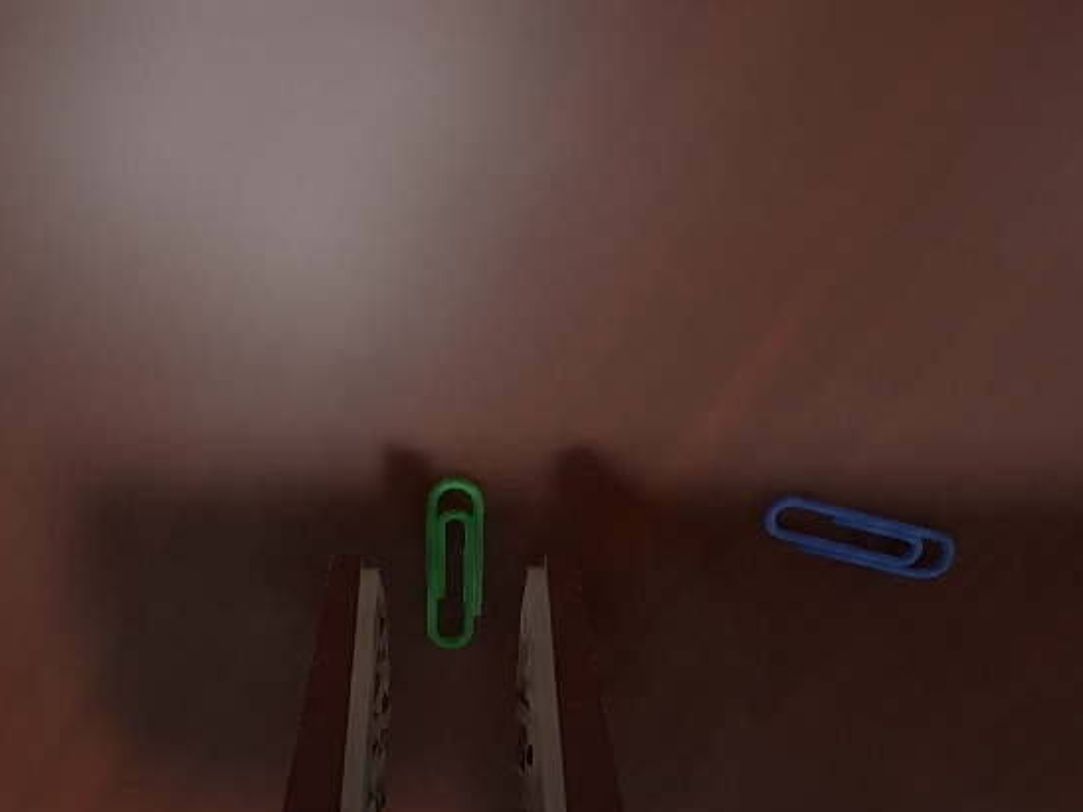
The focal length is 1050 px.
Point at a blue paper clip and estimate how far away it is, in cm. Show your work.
Pixel: (874, 527)
Endpoints: (766, 515), (952, 561)
Apparent size = sqrt((952 - 766)^2 + (561 - 515)^2) = 192 px
True size: about 2.8 cm
Depth = focal length * true size / apparent size = 1050 * 2.8 / 192 = 15.3 cm
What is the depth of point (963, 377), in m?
0.14
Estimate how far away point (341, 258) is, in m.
0.13
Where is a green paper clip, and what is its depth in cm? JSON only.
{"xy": [434, 537], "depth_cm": 14.6}
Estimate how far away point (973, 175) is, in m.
0.12
